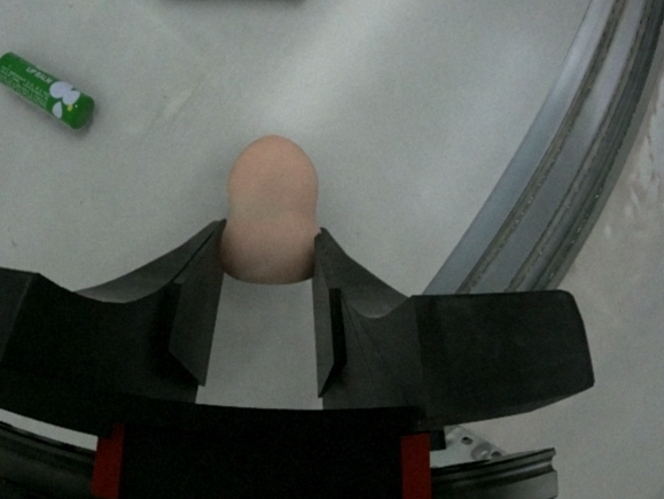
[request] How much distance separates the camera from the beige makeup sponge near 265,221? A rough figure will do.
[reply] 12 centimeters
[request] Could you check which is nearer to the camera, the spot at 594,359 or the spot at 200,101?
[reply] the spot at 200,101
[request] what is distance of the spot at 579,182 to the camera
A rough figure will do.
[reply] 22 centimeters
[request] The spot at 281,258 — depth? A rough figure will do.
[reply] 12 centimeters
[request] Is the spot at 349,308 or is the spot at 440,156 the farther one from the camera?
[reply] the spot at 440,156
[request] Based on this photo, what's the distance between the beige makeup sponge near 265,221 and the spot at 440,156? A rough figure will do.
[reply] 11 centimeters
